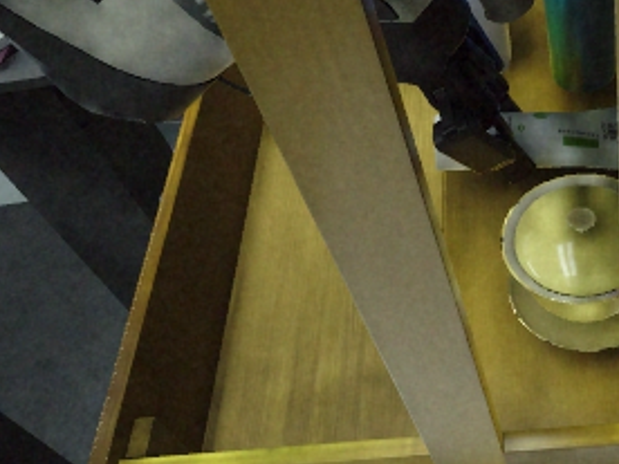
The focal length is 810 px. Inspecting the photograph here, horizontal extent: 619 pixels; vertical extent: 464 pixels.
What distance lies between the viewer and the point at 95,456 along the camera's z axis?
580 mm

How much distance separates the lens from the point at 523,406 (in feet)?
1.600

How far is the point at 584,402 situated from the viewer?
0.476 m

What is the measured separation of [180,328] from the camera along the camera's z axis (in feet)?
2.286

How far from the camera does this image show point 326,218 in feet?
0.992

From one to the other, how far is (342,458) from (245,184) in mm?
399

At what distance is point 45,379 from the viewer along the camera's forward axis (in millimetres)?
1664

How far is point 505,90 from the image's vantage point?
0.581 metres

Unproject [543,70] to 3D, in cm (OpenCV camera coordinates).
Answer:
(19.9, -13.7, 66.5)

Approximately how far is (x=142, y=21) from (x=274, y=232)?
47.9 cm

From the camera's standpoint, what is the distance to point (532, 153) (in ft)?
1.867

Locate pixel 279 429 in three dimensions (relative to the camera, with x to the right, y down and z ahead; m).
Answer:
(-0.022, 0.166, 0.693)

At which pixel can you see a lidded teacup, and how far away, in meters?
(604, 303), 0.452 meters
